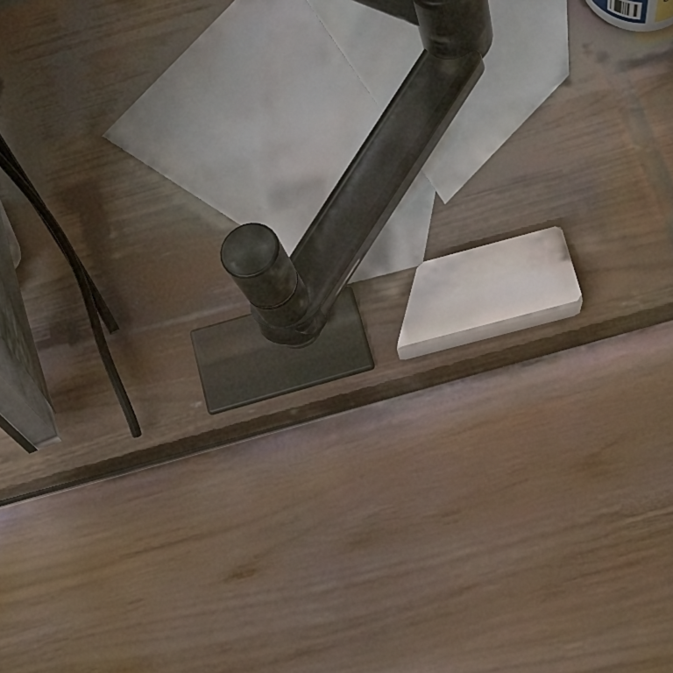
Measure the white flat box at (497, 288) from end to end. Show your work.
True size ≈ 12.7 cm
Edges: (405, 313), (573, 268)
Size in the image = √((573 − 405)² + (313 − 268)²) = 174 px
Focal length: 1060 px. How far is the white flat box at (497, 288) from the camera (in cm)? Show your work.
Depth = focal length × true size / size in the image = 1060 × 12.7 / 174 = 77.4 cm
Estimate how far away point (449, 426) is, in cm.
72.1
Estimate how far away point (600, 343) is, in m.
0.73
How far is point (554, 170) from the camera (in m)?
0.83
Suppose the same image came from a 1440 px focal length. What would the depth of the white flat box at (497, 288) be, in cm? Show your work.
Depth = focal length × true size / size in the image = 1440 × 12.7 / 174 = 105.1 cm
